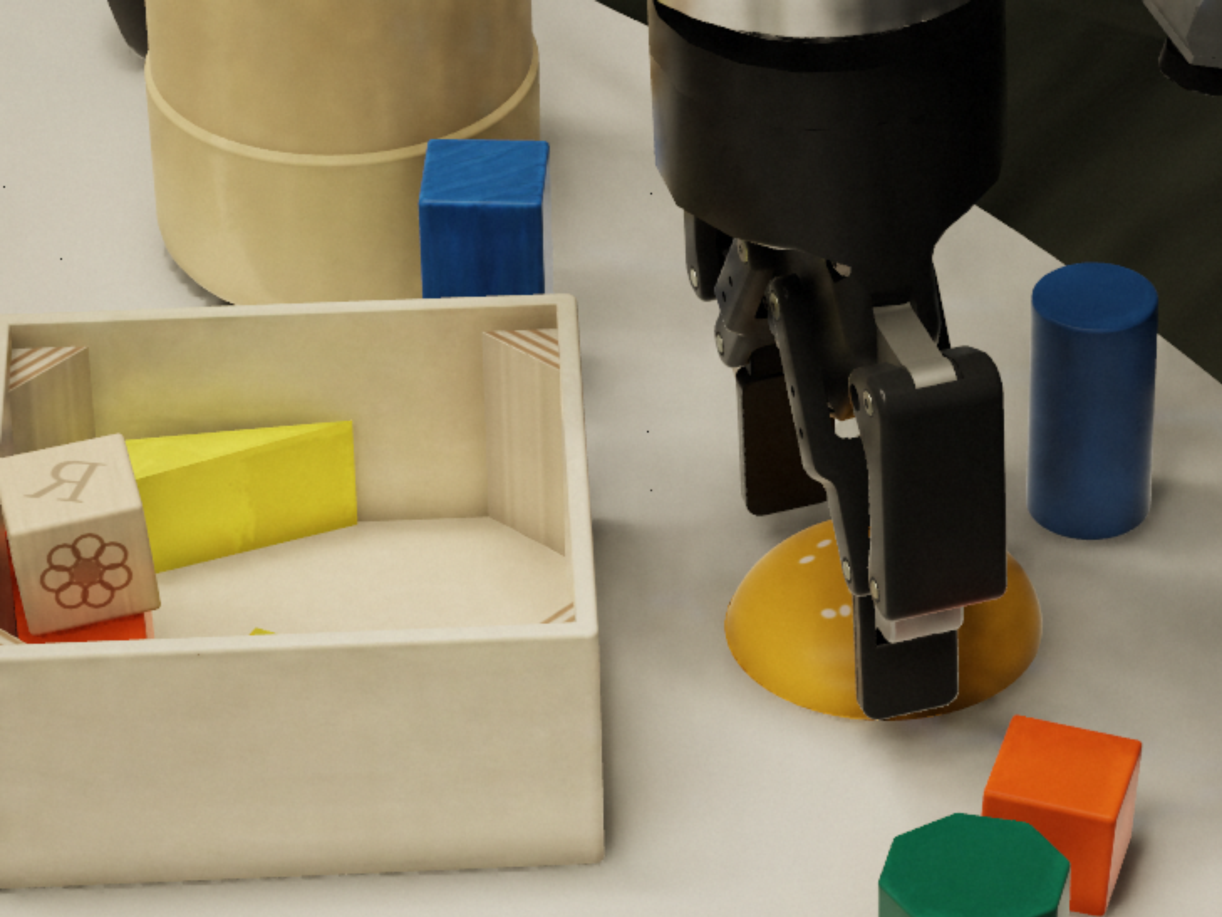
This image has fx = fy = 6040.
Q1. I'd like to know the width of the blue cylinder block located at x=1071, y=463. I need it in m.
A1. Roughly 0.03 m.

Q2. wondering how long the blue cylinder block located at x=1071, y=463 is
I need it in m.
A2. 0.06 m, roughly.

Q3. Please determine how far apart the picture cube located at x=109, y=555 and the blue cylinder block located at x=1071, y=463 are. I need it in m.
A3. About 0.23 m apart.

